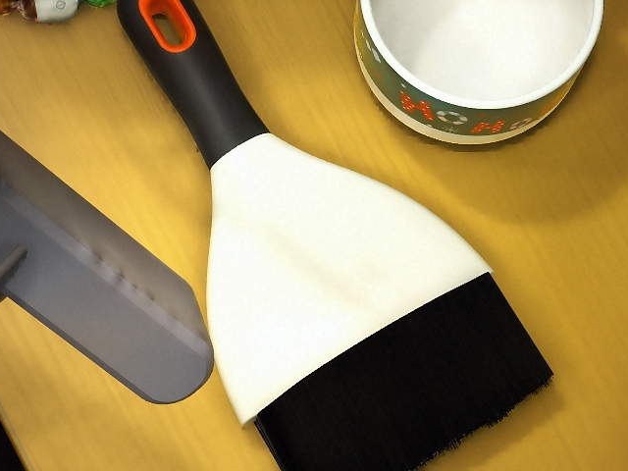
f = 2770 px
Input: Kindly provide the distance between the white hand brush @ [367, 275] and the spot at pixel [60, 77]. (in feet) Number only.
Output: 0.6
Input: Tell me the distance from the viewpoint to the white hand brush @ [367, 275]. (in feet) Number only.
Output: 4.5
Input: Any idea how far the spot at pixel [552, 111] is from the spot at pixel [195, 404]? (in feet) Number only.
Output: 0.8
Input: Judging from the image, how far is the spot at pixel [477, 316] from the spot at pixel [214, 132]? (in feet) Number only.
Output: 0.5
Input: What's the depth of the spot at pixel [60, 77] in this frame? (in feet) Number only.
Output: 4.7
Input: So how far is the spot at pixel [310, 455] from the spot at pixel [619, 58]? (in feet) Number only.
Output: 0.9
Input: Can you tell how far the spot at pixel [310, 455] is from the camera? (in feet) Number only.
Output: 4.4
